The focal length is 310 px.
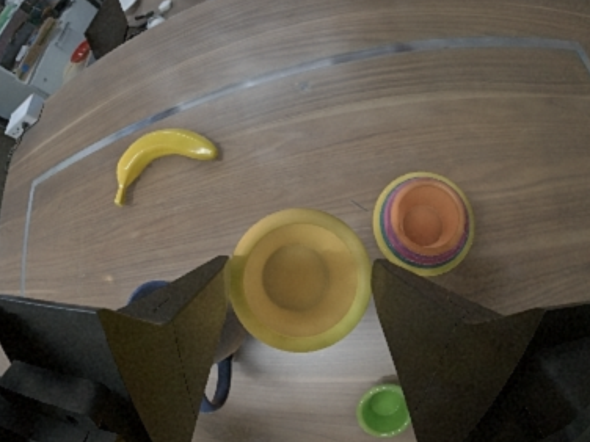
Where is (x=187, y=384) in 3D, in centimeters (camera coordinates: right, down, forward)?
(-2.5, 3.9, 6.3)

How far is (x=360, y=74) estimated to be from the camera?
337 mm

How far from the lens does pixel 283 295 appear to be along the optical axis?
138 millimetres

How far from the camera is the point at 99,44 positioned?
61.4 cm

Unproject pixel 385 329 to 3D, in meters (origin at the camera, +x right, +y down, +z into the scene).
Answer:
(0.030, 0.035, 0.094)

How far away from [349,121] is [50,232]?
21.13 inches

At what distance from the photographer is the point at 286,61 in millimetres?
371

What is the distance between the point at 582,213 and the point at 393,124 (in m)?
0.238

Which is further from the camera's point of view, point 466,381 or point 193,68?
point 193,68

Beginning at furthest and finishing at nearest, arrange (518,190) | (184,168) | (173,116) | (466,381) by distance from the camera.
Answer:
(173,116)
(184,168)
(518,190)
(466,381)

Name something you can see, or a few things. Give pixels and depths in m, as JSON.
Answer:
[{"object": "orange stacking cup", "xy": [430, 202], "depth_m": 0.244}, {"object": "small yellow stacking cup", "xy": [316, 287], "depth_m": 0.140}, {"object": "white power outlet box", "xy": [33, 104], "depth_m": 0.552}, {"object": "yellow toy banana", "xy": [178, 141], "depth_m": 0.351}]

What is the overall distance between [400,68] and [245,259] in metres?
0.328

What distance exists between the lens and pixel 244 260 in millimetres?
109

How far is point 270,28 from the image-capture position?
1.301ft

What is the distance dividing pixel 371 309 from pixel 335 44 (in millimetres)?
325

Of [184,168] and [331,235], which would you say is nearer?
[331,235]

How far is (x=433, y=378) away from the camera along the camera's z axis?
0.215 ft

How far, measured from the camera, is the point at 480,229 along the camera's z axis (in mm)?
263
